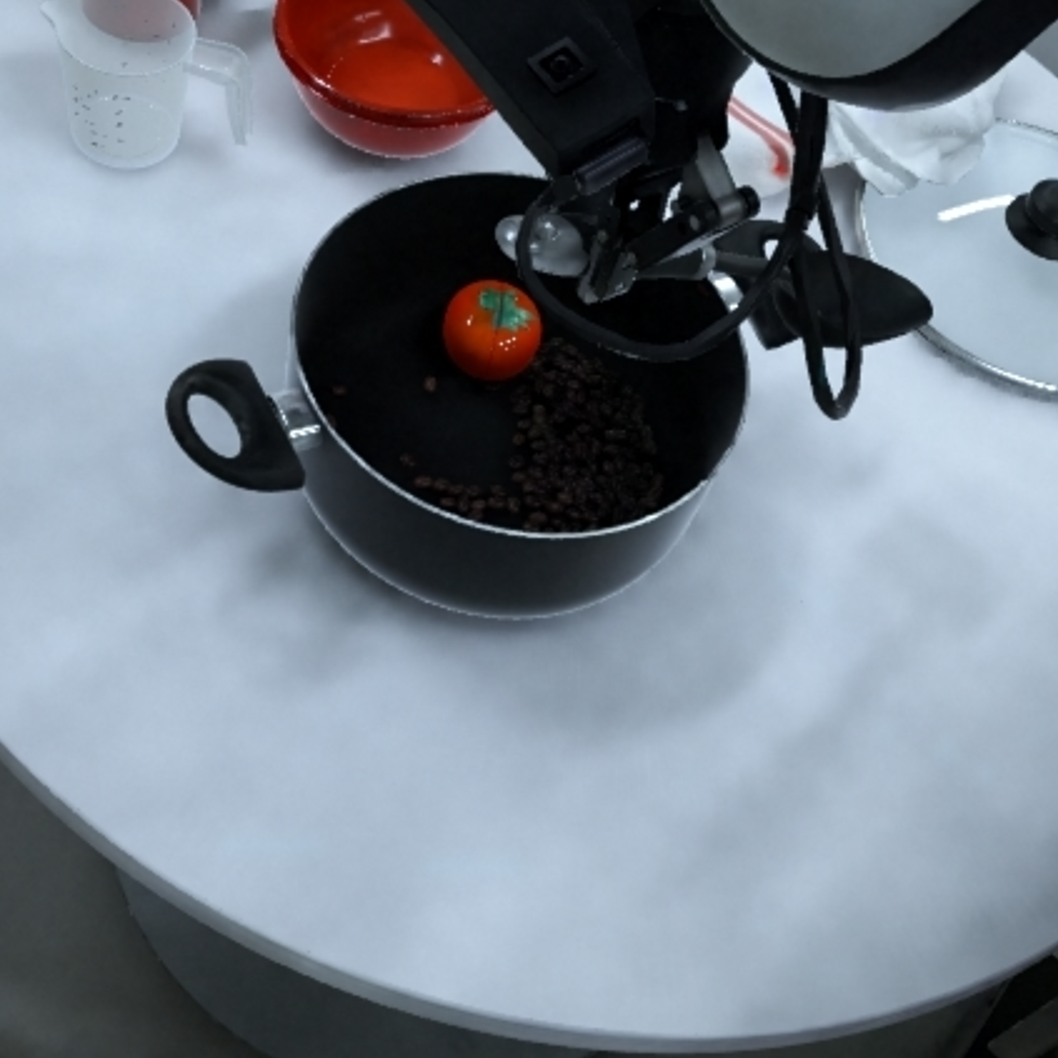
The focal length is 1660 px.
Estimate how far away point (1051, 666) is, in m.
0.936
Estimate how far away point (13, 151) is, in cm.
102.7
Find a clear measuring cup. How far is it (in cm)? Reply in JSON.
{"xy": [116, 51], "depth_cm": 104.2}
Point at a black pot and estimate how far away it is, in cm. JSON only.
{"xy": [348, 291], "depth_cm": 95.5}
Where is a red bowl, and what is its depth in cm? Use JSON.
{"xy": [356, 133], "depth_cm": 103.7}
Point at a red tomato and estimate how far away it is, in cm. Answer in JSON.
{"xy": [476, 323], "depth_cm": 94.9}
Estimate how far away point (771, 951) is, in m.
0.809
